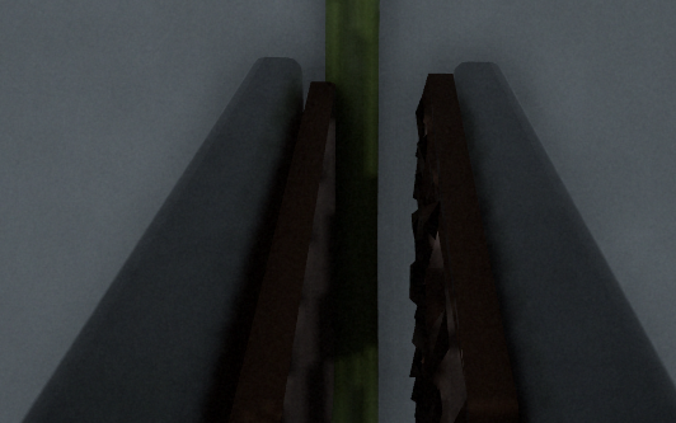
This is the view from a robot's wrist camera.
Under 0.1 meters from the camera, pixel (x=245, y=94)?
yes
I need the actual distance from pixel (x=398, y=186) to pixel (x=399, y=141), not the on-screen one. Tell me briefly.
Measured point to point, pixel (x=398, y=186) and pixel (x=399, y=141) are 0.005 meters apart.
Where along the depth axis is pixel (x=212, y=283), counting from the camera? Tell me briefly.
Pixel (x=212, y=283) has a depth from the camera of 0.047 meters.
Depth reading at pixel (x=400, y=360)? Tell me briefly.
The distance from the camera to pixel (x=400, y=360) is 0.110 meters.
